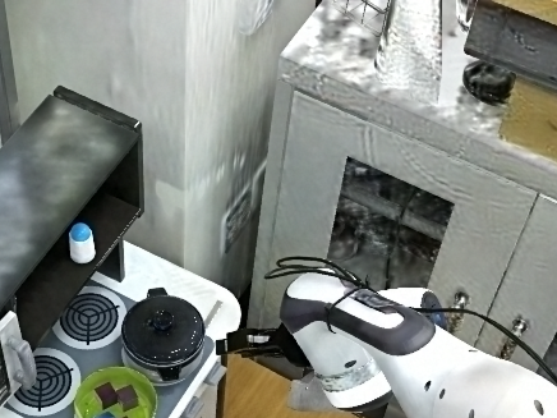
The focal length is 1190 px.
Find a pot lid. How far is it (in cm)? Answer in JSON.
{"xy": [176, 338], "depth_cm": 173.1}
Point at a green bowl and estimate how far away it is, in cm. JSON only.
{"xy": [82, 405], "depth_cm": 172.8}
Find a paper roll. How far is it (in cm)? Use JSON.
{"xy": [410, 24], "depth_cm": 174.9}
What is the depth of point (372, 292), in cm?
133.3
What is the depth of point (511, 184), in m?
1.83
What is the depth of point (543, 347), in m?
2.08
